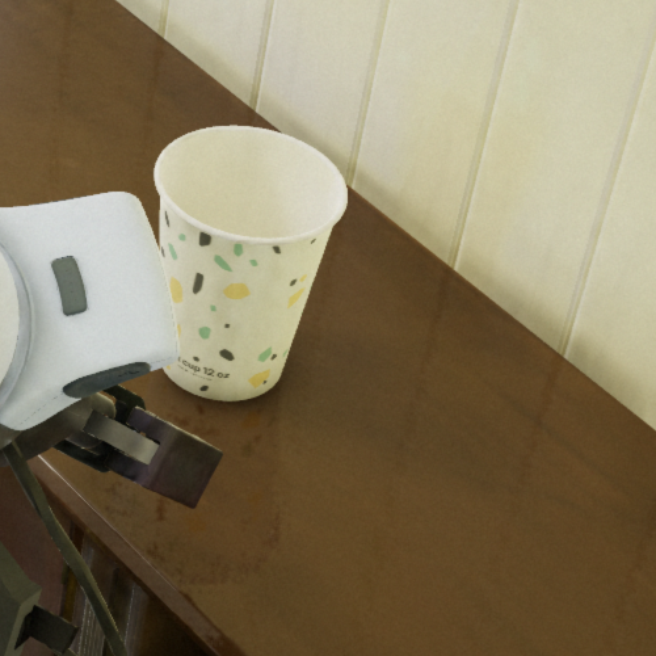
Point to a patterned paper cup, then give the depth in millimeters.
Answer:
(253, 274), 1093 millimeters

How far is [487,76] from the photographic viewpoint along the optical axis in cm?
123.1

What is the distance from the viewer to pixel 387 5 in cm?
127.3

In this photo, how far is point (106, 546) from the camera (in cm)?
107.6

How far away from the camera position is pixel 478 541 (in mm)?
1108

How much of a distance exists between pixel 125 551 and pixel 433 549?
0.140 m

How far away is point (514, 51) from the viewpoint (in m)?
1.210

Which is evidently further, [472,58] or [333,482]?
[472,58]

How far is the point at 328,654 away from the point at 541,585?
0.367ft

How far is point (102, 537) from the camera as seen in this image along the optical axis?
107.8 cm

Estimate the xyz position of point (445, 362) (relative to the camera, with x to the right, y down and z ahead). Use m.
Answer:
(0.058, 0.017, 1.203)

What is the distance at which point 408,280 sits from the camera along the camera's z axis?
49.18 inches

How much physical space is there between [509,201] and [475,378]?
0.347ft

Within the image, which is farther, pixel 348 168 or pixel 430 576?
pixel 348 168

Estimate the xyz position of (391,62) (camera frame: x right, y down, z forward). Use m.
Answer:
(0.033, -0.139, 1.282)

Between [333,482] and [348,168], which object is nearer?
[333,482]

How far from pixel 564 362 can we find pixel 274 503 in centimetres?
19.2

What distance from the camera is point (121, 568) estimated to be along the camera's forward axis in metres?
1.086
